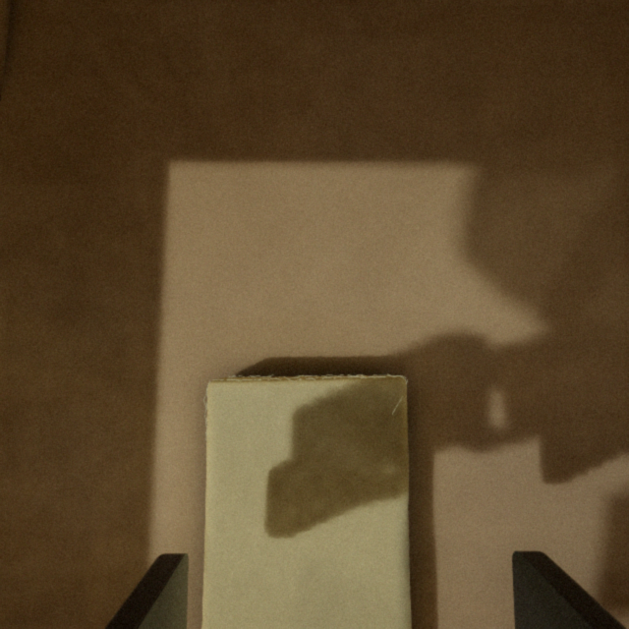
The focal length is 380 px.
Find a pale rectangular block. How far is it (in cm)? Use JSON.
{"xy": [276, 488], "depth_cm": 12.3}
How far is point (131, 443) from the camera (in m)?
0.147
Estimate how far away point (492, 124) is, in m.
0.165
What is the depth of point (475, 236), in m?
0.159
